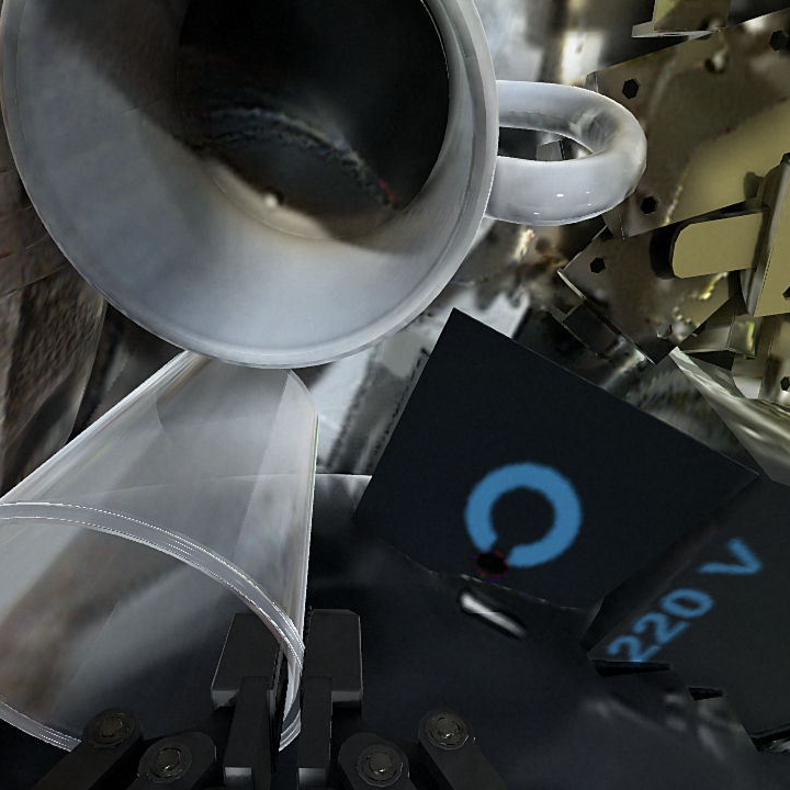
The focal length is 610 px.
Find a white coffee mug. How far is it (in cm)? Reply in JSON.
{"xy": [233, 151], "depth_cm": 16.3}
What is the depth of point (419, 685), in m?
0.161
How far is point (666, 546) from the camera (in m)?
0.148
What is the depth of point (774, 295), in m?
0.158
